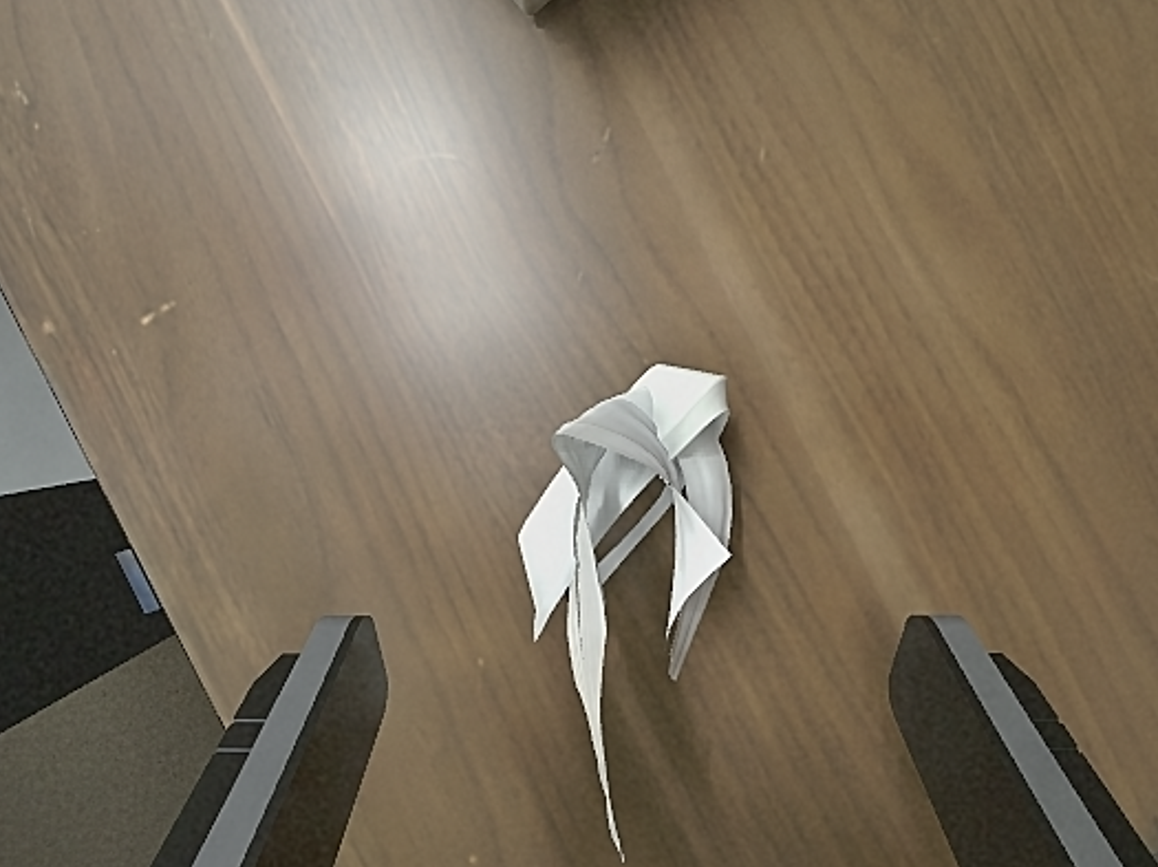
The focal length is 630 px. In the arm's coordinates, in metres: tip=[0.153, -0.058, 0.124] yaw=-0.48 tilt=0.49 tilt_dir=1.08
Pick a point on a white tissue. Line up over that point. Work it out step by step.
White tissue: at (658, 404)
Where the gripper would land: (621, 510)
Offset right in the picture: about 0.010 m
Offset up in the picture: about 0.035 m
Picture right, in the arm's axes = (cos(yaw), sin(yaw)) = (cos(-0.48), sin(-0.48)) = (0.887, -0.462)
Picture up, in the arm's axes = (-sin(yaw), cos(yaw)) = (0.462, 0.887)
Move = offset right * picture right + offset up * picture up = 0.010 * (0.887, -0.462) + 0.035 * (0.462, 0.887) = (0.025, 0.026) m
Goal = tip + move = (0.153, -0.058) + (0.025, 0.026) = (0.178, -0.032) m
Distance to move = sqrt(0.025^2 + 0.026^2) = 0.036 m
Lined up before moving (within 0.02 m)? 0.036 >= 0.02, so no
